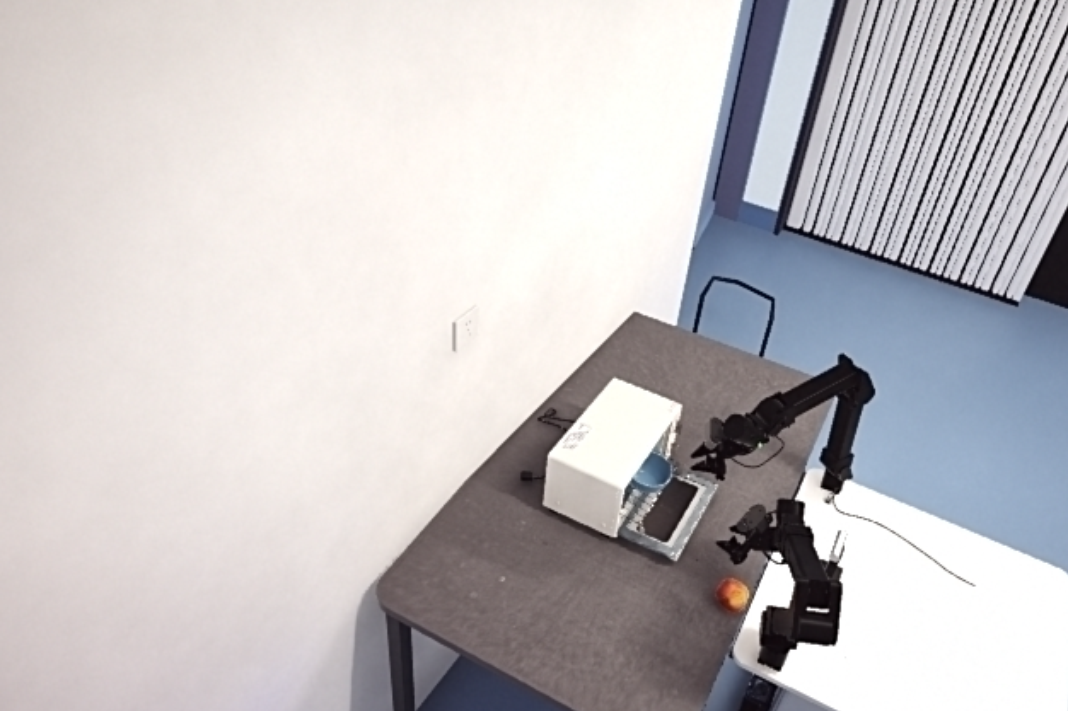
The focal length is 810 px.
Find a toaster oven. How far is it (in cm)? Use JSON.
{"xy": [604, 459], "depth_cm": 192.3}
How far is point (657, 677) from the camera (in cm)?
170.6
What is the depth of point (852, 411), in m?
2.018
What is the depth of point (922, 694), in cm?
177.2
